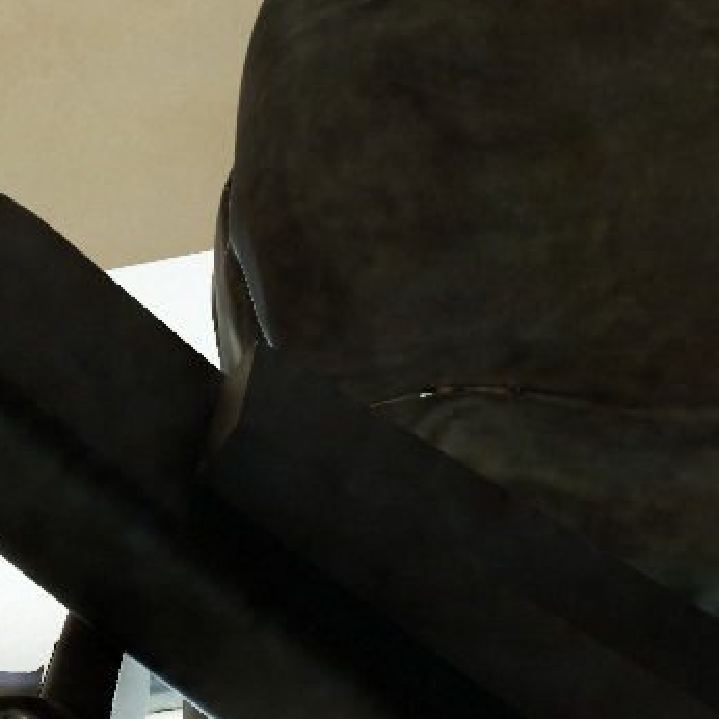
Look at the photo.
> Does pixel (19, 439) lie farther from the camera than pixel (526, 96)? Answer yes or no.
no
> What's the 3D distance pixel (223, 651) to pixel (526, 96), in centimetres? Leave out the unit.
38.7
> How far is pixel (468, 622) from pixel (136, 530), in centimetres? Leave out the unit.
3.5
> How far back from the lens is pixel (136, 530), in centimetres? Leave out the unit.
12.5
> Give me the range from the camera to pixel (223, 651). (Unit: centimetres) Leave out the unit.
12.8
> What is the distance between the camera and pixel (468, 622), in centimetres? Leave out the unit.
13.8
